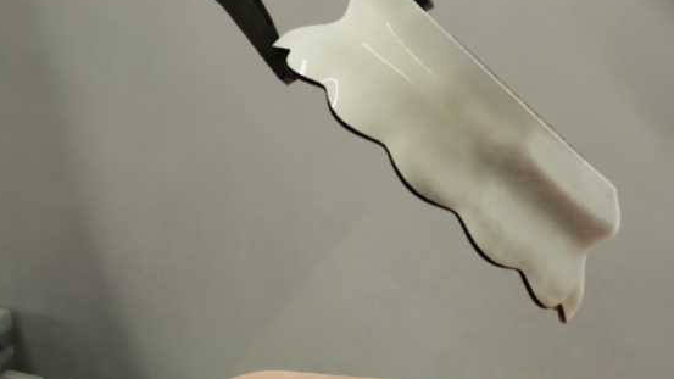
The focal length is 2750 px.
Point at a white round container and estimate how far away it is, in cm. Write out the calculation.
Pixel: (503, 155)
Edge pixels: (334, 23), (586, 256)
Size in pixels = sqrt((586 - 334)**2 + (256 - 23)**2) = 343 px
Physical size ~ 11.7 cm
Distance = focal length * physical size / size in pixels = 2750 * 11.7 / 343 = 93.8 cm
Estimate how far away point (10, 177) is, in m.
1.35
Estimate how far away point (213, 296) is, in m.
1.31
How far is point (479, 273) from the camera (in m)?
1.23
